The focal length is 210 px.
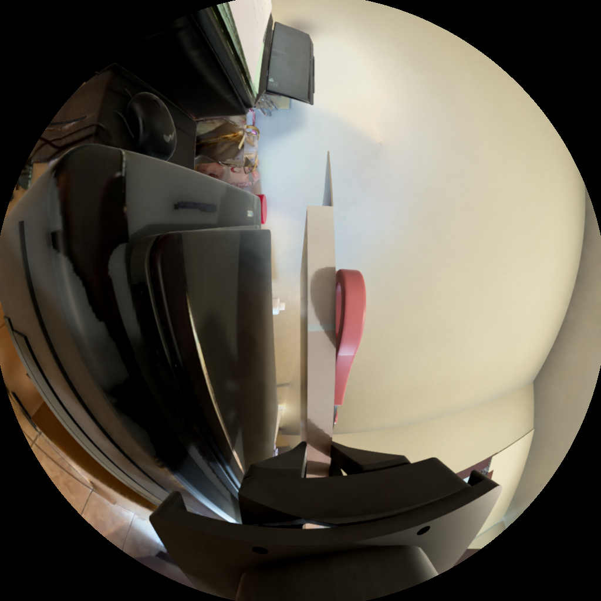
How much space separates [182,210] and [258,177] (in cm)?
36.5

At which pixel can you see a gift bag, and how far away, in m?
(215, 148), 0.242 m

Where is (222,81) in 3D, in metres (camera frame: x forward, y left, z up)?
(0.134, 0.088, 0.246)

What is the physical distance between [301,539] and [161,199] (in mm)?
137

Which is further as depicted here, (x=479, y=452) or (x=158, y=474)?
(x=479, y=452)

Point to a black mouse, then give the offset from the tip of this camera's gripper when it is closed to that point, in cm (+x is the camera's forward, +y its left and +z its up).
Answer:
[151, 128], offset (-0.8, 14.5, 25.7)

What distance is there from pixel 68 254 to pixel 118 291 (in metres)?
0.027

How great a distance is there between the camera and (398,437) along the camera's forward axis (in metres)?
0.776

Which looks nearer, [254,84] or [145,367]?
[145,367]

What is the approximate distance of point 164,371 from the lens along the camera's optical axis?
6.8 centimetres

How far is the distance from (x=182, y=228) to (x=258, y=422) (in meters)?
0.198

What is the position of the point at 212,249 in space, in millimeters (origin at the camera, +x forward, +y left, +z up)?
(95, 42, 25)

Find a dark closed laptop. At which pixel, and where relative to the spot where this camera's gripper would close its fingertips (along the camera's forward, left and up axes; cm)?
[232,357], offset (0.8, 5.4, 6.4)

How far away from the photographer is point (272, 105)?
0.340 m

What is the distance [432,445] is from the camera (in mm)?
743

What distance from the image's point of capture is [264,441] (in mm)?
226

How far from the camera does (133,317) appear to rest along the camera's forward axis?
0.228 feet

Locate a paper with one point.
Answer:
(314, 405)

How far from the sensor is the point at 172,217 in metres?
0.095

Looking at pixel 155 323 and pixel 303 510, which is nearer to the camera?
pixel 303 510

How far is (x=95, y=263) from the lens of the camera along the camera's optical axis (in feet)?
0.154
